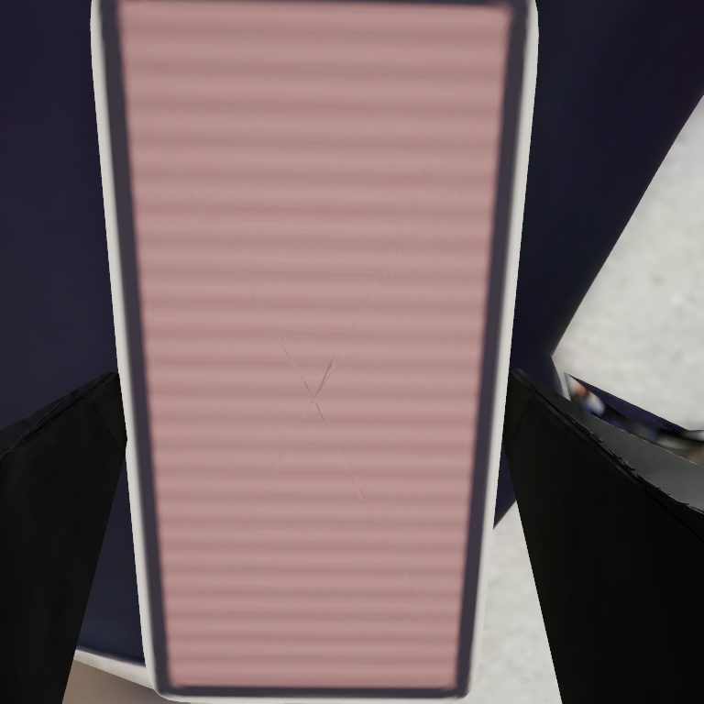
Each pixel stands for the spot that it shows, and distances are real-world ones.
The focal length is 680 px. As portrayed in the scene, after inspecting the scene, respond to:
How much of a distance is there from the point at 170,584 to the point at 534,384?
3.84 inches

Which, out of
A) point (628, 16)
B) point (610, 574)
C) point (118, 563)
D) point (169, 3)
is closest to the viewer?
point (610, 574)

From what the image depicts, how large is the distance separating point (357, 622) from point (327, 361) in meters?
0.07

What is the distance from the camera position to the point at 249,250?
0.458 feet

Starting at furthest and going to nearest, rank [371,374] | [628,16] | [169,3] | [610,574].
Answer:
[628,16], [371,374], [169,3], [610,574]

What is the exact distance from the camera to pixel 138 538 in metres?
0.16

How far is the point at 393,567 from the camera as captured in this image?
163mm

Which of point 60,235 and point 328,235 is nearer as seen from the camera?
point 328,235

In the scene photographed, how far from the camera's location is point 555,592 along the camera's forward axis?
12.3 cm

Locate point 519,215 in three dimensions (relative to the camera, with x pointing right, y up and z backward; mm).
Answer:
(34, 28, -138)

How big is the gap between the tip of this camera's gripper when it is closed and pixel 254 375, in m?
0.01

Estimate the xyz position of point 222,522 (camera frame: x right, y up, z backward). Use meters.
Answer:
(-0.030, -0.040, -0.159)

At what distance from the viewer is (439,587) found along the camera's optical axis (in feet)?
0.54

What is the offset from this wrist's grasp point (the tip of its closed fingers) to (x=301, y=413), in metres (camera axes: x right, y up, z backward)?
(-0.003, -0.011, -0.003)

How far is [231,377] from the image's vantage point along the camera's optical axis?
0.15m

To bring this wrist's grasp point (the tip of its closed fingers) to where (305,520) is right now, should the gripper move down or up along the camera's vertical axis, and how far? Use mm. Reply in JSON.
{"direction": "down", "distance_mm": 36}

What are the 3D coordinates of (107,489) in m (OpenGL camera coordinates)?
(-0.050, -0.028, -0.141)

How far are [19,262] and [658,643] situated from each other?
18.3 centimetres

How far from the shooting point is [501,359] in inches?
5.81

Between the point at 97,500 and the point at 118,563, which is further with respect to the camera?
the point at 118,563

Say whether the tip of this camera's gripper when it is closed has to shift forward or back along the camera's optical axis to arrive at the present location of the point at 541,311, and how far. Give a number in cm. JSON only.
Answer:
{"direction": "forward", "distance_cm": 5.7}

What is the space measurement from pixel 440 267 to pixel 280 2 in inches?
2.30

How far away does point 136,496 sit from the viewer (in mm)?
157

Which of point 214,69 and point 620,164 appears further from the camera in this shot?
point 620,164

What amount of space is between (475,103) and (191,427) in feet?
0.29

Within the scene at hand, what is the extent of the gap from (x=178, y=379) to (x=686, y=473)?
100 millimetres

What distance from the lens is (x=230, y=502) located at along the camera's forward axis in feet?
0.52
